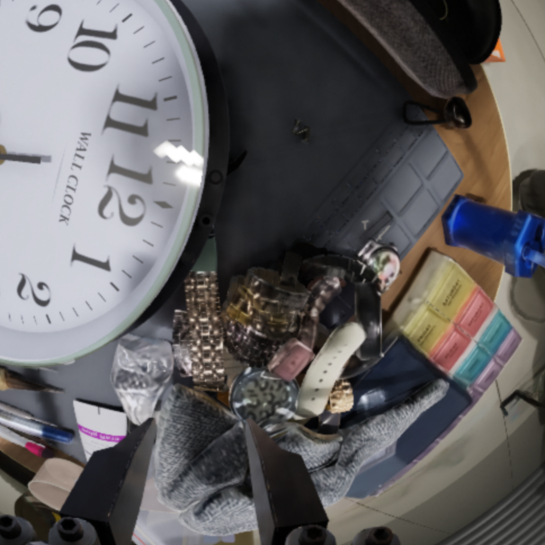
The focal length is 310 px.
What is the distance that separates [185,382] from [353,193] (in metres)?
0.162

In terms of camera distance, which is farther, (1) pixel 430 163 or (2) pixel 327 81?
(1) pixel 430 163

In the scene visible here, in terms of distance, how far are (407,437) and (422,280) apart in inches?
5.24

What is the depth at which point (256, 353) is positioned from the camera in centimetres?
15.7

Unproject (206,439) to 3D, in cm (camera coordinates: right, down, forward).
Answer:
(-3.2, 9.1, 14.7)

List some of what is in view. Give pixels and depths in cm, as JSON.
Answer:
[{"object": "blue cylinder", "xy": [498, 238], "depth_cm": 14.6}, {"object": "metal watch bracelet", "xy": [203, 312], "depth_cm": 15.9}, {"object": "pink watch", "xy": [307, 337], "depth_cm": 16.3}, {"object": "glasses case", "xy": [467, 36], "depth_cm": 14.4}, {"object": "colourful pill organizer", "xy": [452, 315], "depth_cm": 18.3}]

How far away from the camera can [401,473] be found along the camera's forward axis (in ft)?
0.823

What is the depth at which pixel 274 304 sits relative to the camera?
14.7cm

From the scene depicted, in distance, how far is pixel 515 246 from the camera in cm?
13.1

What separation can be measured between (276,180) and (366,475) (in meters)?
0.253

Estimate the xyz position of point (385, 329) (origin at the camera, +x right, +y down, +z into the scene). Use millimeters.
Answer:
(77, 38, 197)

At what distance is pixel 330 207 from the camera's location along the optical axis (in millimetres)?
173

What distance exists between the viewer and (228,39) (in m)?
0.130

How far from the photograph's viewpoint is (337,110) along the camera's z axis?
15.4cm

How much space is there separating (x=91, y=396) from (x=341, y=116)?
253 mm

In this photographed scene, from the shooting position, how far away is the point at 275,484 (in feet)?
0.208

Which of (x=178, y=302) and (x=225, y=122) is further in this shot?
(x=178, y=302)
